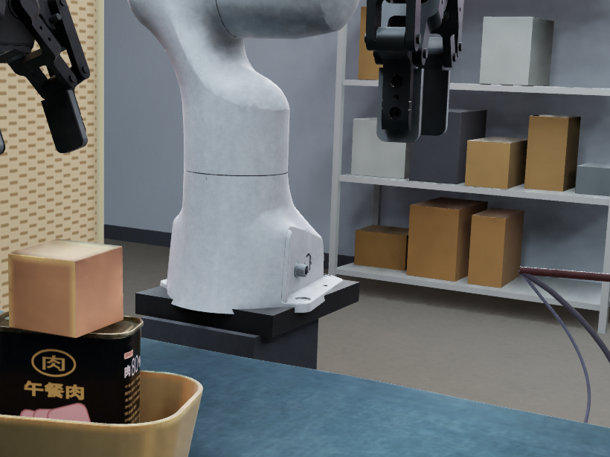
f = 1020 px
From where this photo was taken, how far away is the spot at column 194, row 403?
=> Close to 0.646m.
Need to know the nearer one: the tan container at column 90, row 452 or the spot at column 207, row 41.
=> It's the tan container at column 90, row 452.
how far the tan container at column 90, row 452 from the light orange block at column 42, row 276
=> About 0.109m apart.
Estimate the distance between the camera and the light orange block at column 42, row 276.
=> I'd say 0.614m.
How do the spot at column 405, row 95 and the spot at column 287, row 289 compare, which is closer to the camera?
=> That's the spot at column 405, row 95.
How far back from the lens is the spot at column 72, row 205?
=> It's 1.896m away.
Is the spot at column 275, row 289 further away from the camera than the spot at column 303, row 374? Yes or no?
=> Yes
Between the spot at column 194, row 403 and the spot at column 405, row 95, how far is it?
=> That's roughly 0.252m.
